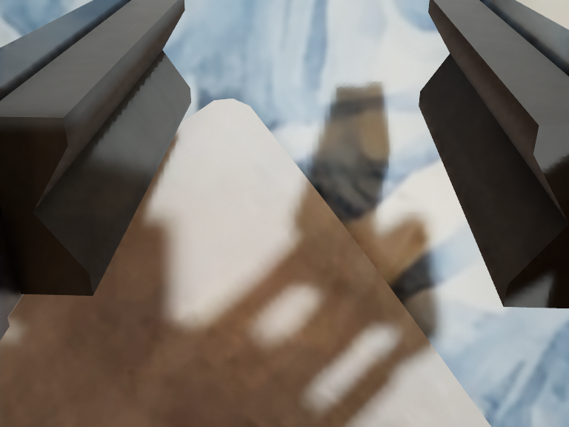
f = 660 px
Question: I'd like the distance from the camera to the spot at pixel x=7, y=27. Roughly is fine.
Answer: 16 cm

Question: what depth is the spot at pixel x=444, y=243 at
Roughly is fine.
Answer: 17 cm

Question: From where this photo was taken, how far away is the spot at pixel x=363, y=327? Roughly is fine.
Answer: 16 cm

